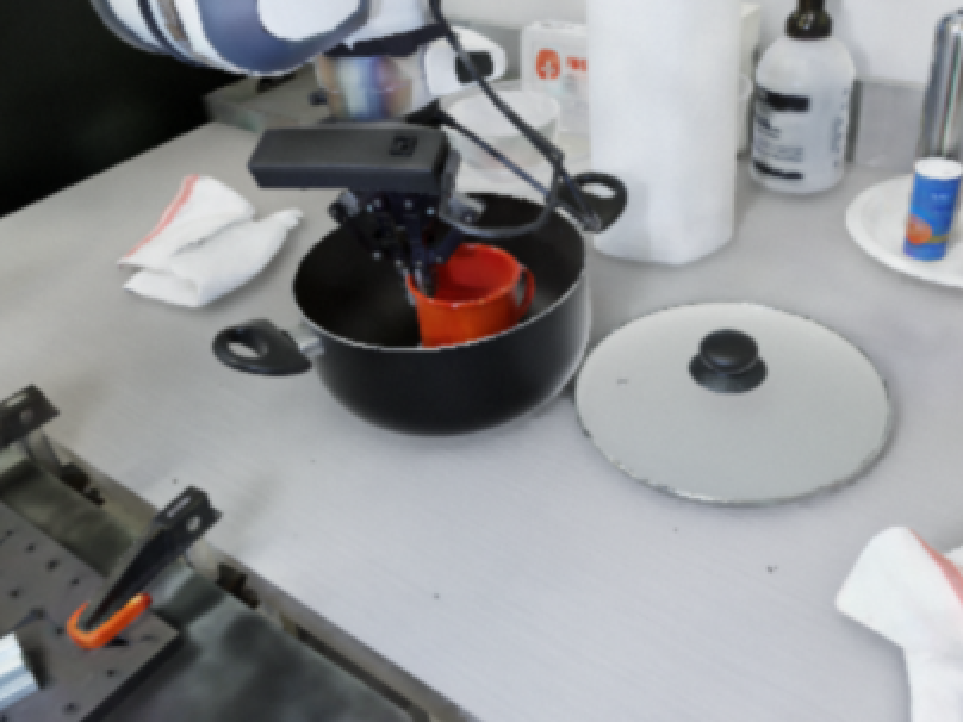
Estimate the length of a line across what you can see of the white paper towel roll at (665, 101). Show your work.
Physical size ≈ 13.9 cm
Endpoints: (589, 101), (738, 101)
Apparent size = 738 - 589 = 149 px
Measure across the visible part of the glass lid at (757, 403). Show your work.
Physical size ≈ 24.4 cm
Endpoints: (572, 403), (890, 403)
Apparent size = 890 - 572 = 318 px
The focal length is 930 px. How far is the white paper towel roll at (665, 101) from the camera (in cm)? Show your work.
Distance = focal length · physical size / apparent size = 930 · 13.9 / 149 = 86.8 cm
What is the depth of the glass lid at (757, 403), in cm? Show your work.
Distance = focal length · physical size / apparent size = 930 · 24.4 / 318 = 71.4 cm
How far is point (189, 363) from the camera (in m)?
0.853
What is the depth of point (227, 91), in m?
1.361
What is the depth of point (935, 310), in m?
0.823
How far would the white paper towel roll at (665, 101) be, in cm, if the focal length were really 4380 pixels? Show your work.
Distance = focal length · physical size / apparent size = 4380 · 13.9 / 149 = 408.6 cm
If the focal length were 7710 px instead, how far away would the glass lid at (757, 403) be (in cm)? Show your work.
Distance = focal length · physical size / apparent size = 7710 · 24.4 / 318 = 591.6 cm
